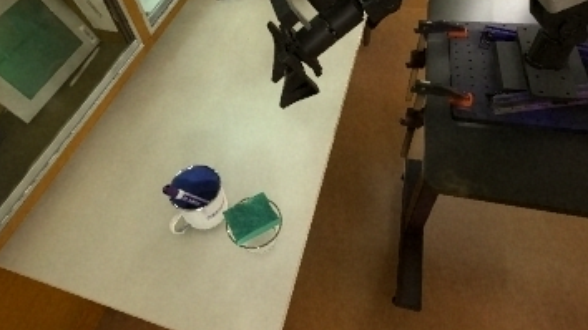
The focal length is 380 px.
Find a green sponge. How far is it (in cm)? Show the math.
Location: (258, 211)
Edge pixels: (230, 228), (272, 207)
Size in pixels = sqrt((272 - 230)**2 + (228 - 207)**2) = 47 px
Real size ~ 7.6 cm
Depth = focal length * real size / size in pixels = 380 * 7.6 / 47 = 61.4 cm
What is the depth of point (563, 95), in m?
0.65
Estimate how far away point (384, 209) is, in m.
1.52
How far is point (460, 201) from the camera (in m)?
1.50
